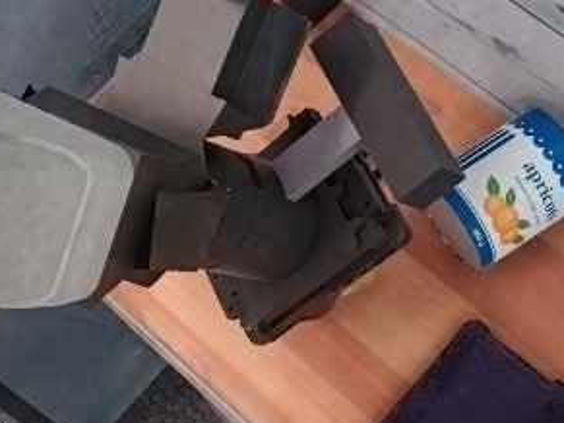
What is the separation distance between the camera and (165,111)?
43.3 centimetres

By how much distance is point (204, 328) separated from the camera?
648mm

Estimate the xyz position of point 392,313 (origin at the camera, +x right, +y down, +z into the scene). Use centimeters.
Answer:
(6.4, 5.9, 63.8)

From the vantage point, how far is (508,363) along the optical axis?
23.83 inches

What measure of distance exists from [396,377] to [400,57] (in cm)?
21.1

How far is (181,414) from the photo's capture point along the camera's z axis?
46.00 inches

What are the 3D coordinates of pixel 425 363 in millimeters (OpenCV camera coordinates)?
(82, 87, 623)

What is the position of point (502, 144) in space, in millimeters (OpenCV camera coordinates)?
(122, -37, 606)

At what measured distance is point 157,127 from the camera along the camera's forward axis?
435 millimetres

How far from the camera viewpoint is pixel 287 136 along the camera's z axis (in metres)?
0.55

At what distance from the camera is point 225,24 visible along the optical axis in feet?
1.40

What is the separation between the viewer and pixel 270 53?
45.1 cm

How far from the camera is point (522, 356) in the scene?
618 millimetres

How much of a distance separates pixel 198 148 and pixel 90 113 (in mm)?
47
